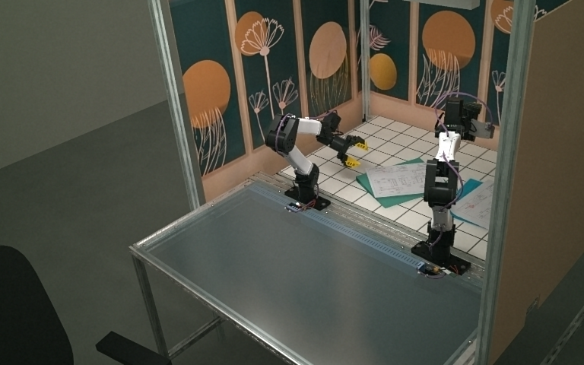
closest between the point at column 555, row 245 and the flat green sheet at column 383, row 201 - The point at column 555, row 245.
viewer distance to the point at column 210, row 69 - 222 cm.
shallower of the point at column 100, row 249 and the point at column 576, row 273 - The point at column 576, row 273.
